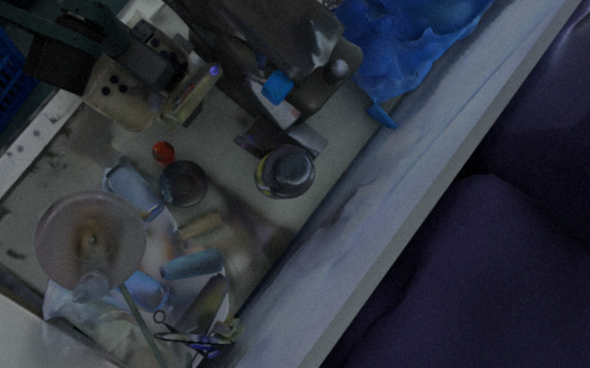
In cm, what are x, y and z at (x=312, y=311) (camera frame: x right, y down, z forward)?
(2.4, 17.5, 65.7)

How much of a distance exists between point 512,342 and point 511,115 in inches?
11.99

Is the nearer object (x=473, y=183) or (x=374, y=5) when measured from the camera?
(x=473, y=183)

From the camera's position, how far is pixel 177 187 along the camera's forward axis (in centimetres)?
91.4

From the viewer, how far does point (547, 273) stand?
0.626 m

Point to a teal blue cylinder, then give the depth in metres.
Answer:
(181, 264), 0.868 metres

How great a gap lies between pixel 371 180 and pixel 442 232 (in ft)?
0.754

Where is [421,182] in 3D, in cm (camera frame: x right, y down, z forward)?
(17.1, -0.2, 66.2)

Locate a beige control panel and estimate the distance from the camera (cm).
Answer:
(188,111), 71.1 cm

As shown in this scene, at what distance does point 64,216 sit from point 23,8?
121.4 cm

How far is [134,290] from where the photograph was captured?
0.835m

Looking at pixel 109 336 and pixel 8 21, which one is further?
pixel 109 336

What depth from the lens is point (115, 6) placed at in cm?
162.9

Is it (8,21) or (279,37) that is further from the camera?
(279,37)

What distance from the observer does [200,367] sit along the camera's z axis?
2.937 ft

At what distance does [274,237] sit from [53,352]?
1.462 feet

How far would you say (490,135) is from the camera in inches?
27.33

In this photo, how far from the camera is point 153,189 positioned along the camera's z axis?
868 mm

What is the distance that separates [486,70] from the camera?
2.493 feet
